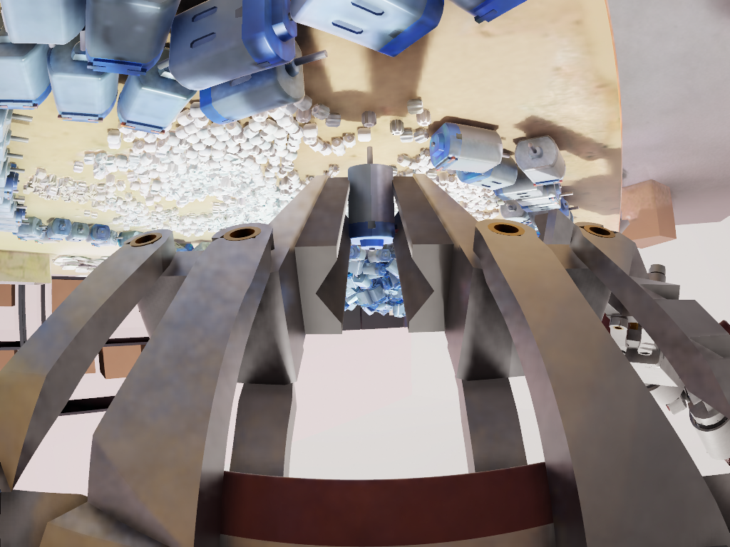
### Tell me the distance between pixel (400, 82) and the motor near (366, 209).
Approximately 4.2 centimeters

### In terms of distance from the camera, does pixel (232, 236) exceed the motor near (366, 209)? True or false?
False

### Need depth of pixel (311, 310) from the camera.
Approximately 6.9 centimeters

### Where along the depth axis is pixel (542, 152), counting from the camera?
Approximately 13.1 centimeters

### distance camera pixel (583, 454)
Approximately 1.7 centimeters

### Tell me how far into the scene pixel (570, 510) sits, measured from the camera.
Approximately 1.5 centimeters

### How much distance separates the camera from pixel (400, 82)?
Approximately 10.0 centimeters

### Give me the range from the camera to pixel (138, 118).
Approximately 8.1 centimeters

